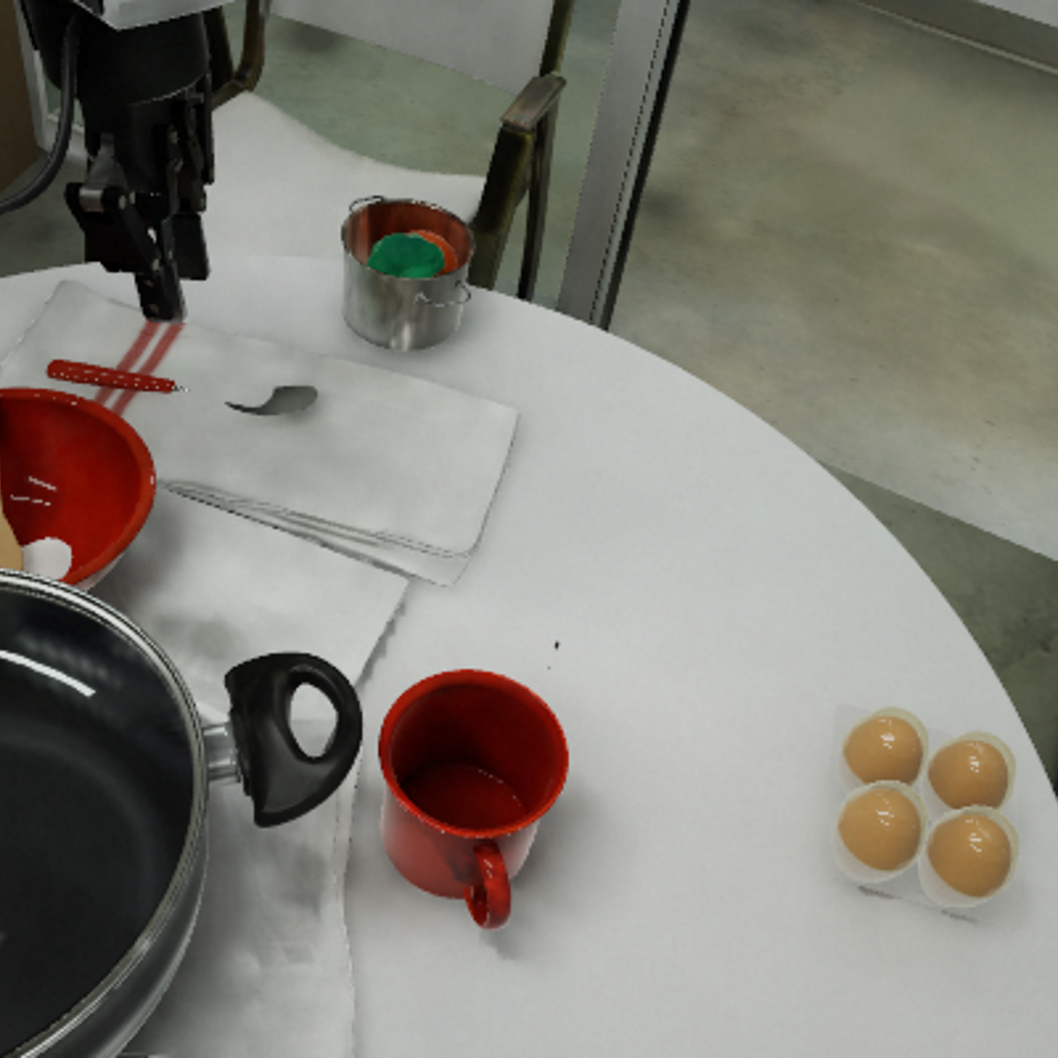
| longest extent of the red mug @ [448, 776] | 4 inches |
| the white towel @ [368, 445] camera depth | 32 inches |
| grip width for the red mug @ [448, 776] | 3 inches |
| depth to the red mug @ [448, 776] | 26 inches |
